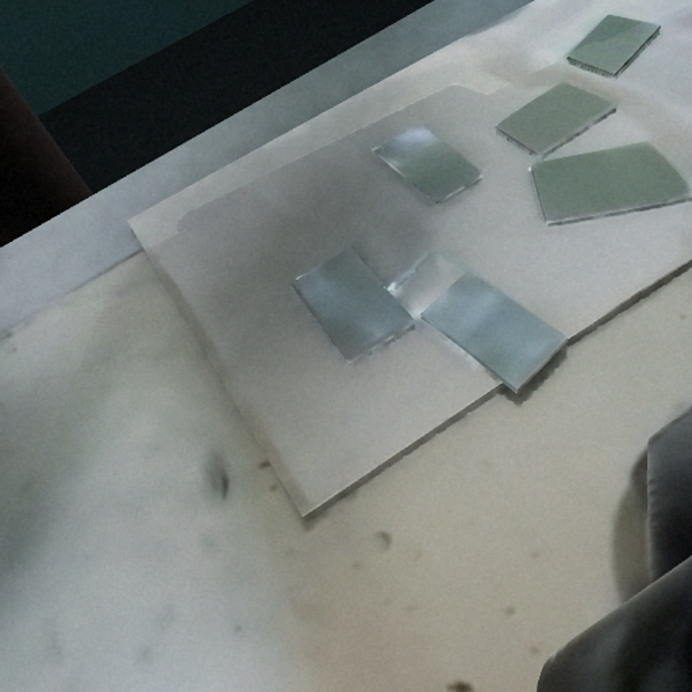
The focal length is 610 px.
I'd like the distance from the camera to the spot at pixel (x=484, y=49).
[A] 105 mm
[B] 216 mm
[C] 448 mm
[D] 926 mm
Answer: [B] 216 mm
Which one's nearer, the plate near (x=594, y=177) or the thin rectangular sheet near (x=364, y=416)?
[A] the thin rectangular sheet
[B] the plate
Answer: [A] the thin rectangular sheet
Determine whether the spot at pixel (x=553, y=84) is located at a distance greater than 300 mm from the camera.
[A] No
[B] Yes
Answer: [A] No
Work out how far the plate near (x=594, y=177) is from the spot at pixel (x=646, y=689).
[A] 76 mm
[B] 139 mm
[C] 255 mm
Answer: [B] 139 mm
